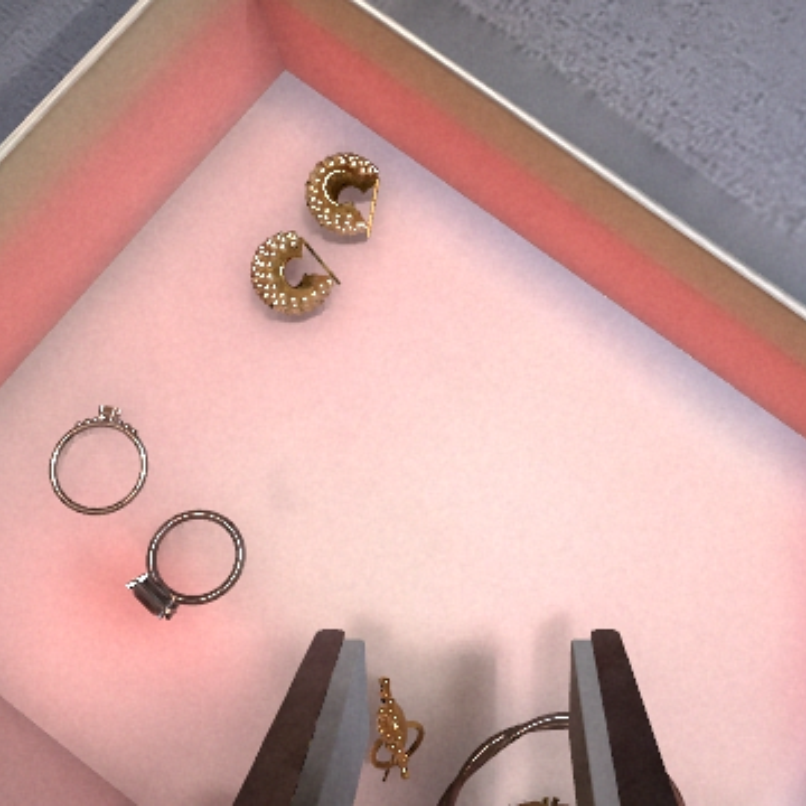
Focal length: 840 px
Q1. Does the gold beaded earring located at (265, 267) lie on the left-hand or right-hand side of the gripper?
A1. left

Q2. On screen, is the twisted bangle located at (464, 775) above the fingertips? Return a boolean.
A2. false

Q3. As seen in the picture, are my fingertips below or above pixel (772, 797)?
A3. above

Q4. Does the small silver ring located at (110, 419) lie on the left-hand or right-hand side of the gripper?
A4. left

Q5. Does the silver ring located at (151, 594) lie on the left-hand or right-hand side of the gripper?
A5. left

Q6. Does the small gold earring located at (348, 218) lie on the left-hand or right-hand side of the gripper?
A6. left

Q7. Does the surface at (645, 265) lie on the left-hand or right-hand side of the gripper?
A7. right

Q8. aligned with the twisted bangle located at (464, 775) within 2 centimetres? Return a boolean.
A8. false

